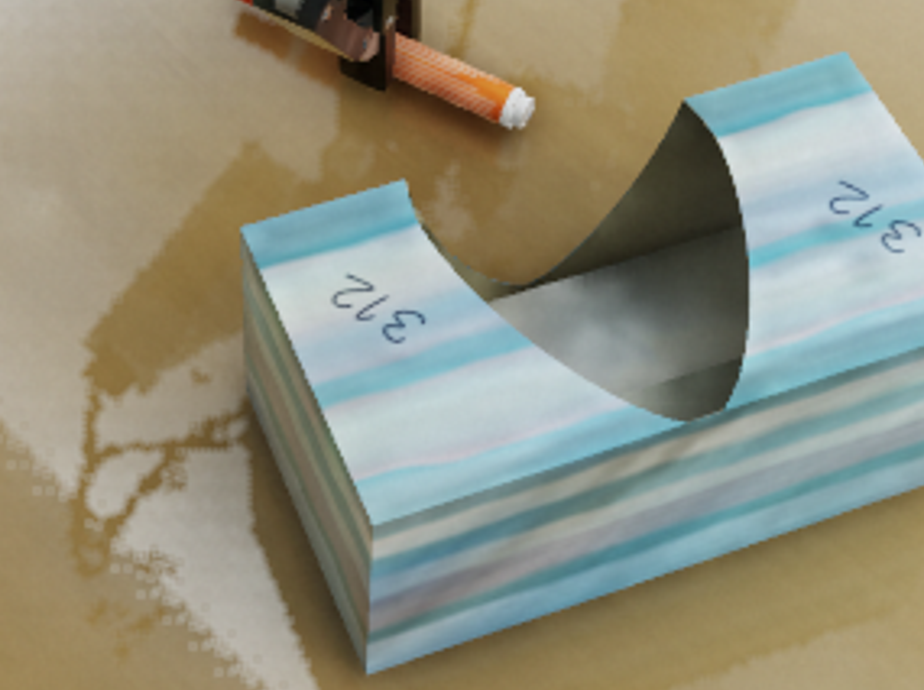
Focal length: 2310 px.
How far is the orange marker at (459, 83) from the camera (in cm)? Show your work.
Real size ≈ 5.8 cm
Edges: (395, 54), (531, 116)
Size in the image = sqrt((531 - 395)^2 + (116 - 54)^2) = 149 px
Distance = focal length * real size / size in the image = 2310 * 5.8 / 149 = 89.9 cm
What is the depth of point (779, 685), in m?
0.752
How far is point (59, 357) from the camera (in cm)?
83.4
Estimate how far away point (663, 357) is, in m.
0.820
